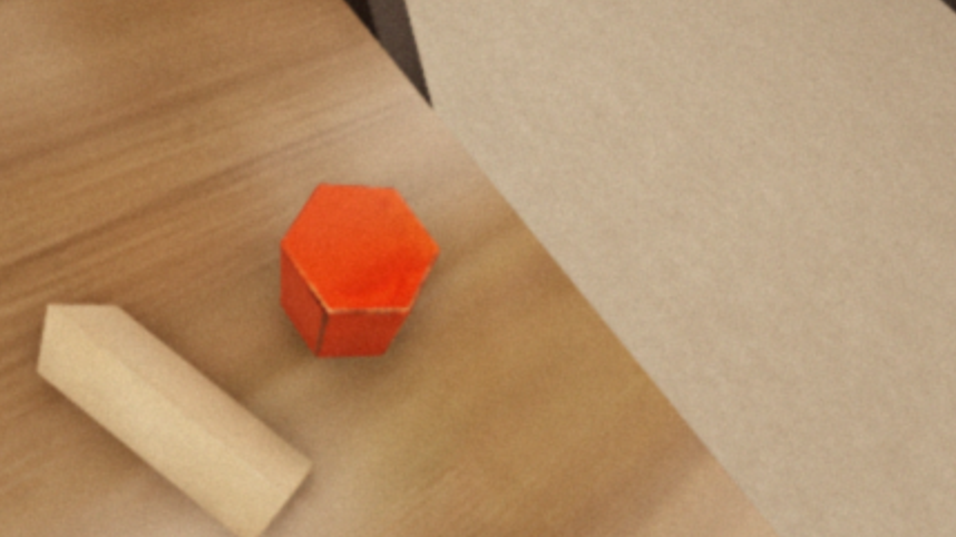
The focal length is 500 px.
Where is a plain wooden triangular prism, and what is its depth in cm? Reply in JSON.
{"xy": [181, 440], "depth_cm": 12.6}
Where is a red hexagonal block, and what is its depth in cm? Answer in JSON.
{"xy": [335, 295], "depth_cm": 12.4}
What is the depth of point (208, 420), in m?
0.13
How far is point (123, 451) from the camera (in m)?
0.14
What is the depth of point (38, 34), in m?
0.18
